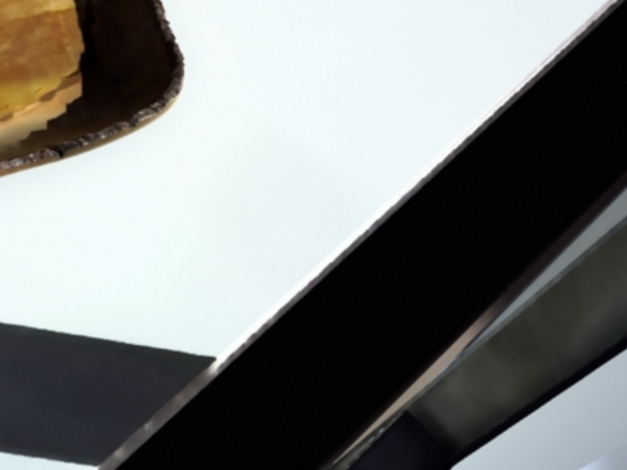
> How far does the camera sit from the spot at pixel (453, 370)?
approximately 1.06 m
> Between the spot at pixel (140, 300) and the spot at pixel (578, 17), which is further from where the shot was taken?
the spot at pixel (578, 17)
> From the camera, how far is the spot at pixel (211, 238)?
approximately 1.22 m
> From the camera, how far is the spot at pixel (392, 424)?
approximately 1.14 m
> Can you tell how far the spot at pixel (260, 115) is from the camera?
approximately 1.27 m
